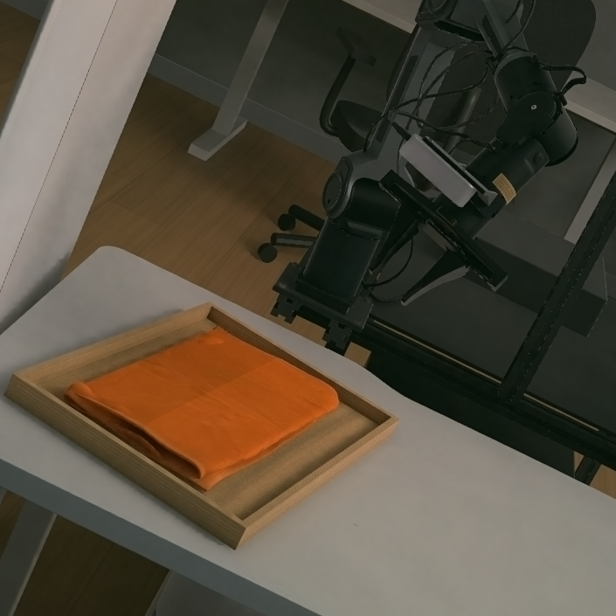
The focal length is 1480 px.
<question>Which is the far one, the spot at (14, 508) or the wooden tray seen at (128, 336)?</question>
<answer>The spot at (14, 508).</answer>
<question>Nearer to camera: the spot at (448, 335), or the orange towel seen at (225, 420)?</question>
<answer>The orange towel seen at (225, 420).</answer>
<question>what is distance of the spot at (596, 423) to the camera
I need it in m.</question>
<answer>2.00 metres.</answer>
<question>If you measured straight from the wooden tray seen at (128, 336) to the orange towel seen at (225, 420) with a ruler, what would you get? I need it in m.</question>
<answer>0.17 metres.</answer>
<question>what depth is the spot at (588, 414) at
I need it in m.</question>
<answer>2.02 metres.</answer>
